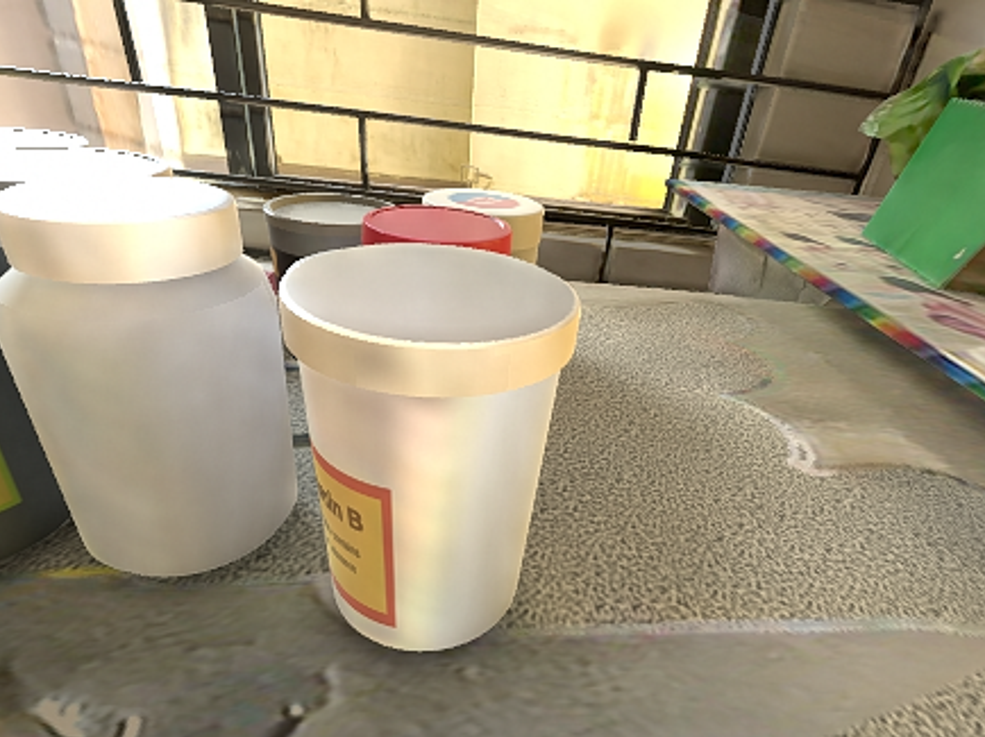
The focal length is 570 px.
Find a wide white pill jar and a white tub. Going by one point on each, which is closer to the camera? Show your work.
Wide white pill jar: pixel (150, 393), depth ≈ 18.2 cm
White tub: pixel (391, 431), depth ≈ 15.6 cm
Compare the depths: 15.6 < 18.2
Closer to the camera: white tub
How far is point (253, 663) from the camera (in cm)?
20.3
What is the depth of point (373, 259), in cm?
19.0
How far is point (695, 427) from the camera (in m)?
0.375
